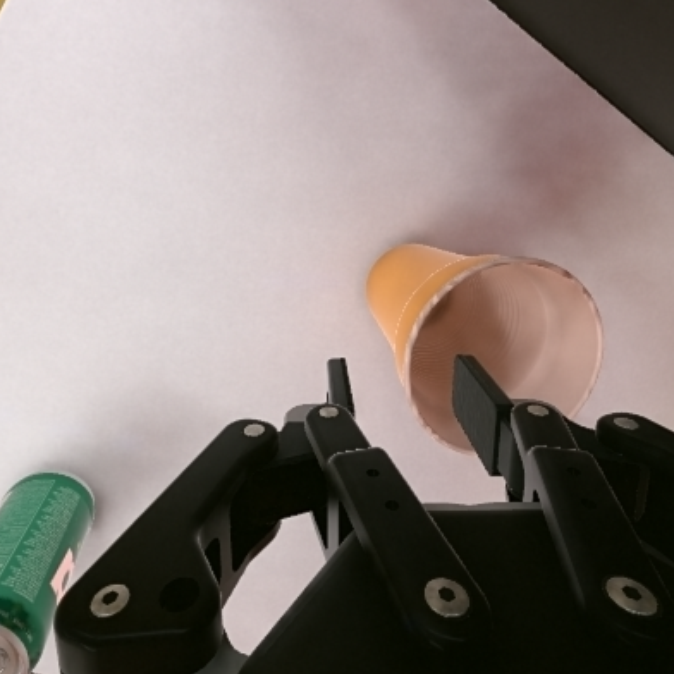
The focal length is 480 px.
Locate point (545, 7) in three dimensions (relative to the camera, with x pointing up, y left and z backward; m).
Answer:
(0.180, -0.114, -0.240)

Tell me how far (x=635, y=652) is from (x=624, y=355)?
33.8 cm

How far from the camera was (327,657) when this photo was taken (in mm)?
72

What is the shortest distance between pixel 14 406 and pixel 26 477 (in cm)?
4.4

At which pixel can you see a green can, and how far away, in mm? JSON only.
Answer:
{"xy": [21, 573], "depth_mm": 237}

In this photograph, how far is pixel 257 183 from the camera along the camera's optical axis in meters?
0.266

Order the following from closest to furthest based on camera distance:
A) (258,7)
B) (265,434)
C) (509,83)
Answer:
(265,434), (258,7), (509,83)

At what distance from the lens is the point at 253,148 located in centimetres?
25.9

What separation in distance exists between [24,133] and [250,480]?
0.235 meters

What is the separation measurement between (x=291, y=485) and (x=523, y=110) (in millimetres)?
270

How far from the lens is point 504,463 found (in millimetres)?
136

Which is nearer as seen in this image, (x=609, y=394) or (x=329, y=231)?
(x=329, y=231)

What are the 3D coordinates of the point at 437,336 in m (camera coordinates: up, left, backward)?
(0.004, -0.061, -0.302)

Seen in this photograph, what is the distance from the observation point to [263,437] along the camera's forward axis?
11.5 centimetres

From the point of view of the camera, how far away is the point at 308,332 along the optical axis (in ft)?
1.005

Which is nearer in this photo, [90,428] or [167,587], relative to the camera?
[167,587]

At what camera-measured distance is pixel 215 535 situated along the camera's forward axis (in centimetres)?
9.8

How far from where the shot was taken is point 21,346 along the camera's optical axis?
273mm
